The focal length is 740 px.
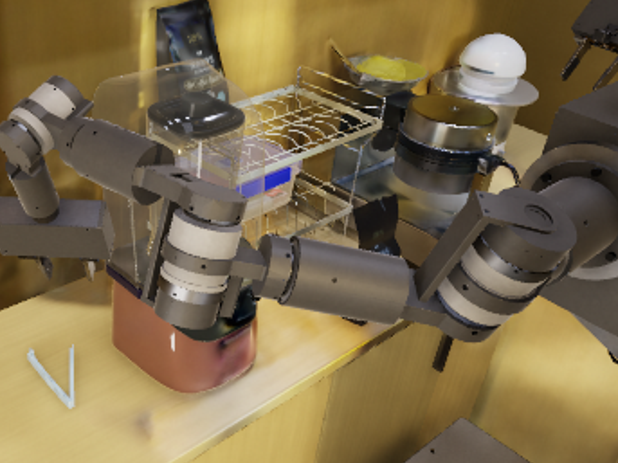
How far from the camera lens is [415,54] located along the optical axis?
1925mm

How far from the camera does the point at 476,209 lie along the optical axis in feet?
2.358

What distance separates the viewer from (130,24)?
1226mm

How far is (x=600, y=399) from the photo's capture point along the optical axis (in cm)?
181.8

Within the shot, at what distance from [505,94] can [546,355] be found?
2.127ft

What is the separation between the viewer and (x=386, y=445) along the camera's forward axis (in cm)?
168.5

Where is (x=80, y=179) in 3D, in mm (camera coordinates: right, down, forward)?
(-407, -94, 1283)

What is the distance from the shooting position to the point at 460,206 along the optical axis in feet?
5.460

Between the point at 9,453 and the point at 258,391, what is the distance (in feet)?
1.318

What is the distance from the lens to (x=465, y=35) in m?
2.065

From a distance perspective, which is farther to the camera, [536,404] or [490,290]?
[536,404]

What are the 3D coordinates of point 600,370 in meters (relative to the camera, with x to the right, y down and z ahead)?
(0.663, 0.323, 1.795)

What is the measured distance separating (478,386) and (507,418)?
12.1cm

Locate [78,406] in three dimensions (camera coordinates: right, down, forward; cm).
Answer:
(-36.0, 27.3, 110.8)

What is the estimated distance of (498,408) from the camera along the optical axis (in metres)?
2.026

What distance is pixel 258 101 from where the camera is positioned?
1508 mm

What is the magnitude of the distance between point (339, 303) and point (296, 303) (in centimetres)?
4.3

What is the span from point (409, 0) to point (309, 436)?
103.9 cm

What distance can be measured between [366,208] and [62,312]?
580 millimetres
